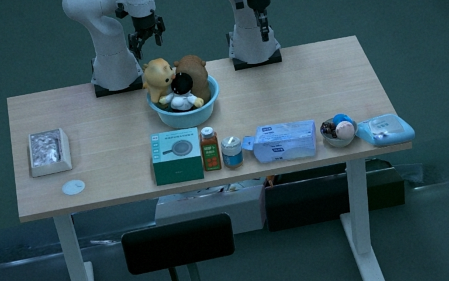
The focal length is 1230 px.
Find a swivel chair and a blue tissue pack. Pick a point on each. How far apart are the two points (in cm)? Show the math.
Swivel chair: pixel (214, 235), depth ≈ 351.5 cm
Blue tissue pack: pixel (282, 142), depth ≈ 391.2 cm
Difference in the image plane ≈ 33.8 cm
Depth difference = 391.2 − 351.5 = 39.7 cm
Straight-line distance = √(difference in the image plane² + depth difference²) = √(33.8² + 39.7²) = 52.1 cm
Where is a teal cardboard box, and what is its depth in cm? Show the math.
Position in the image: (185, 166)
Opposite edges: (172, 131), (180, 182)
Span in pixels = √((180 − 172)² + (182 − 131)²) = 52 px
Actual span ≈ 17.4 cm
Distance = focal length × actual span / span in pixels = 1230 × 17.4 / 52 = 411.6 cm
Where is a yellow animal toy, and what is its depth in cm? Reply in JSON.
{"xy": [157, 87], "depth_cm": 409.7}
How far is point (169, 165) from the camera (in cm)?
389.4
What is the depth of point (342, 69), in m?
4.307
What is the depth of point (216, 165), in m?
3.947
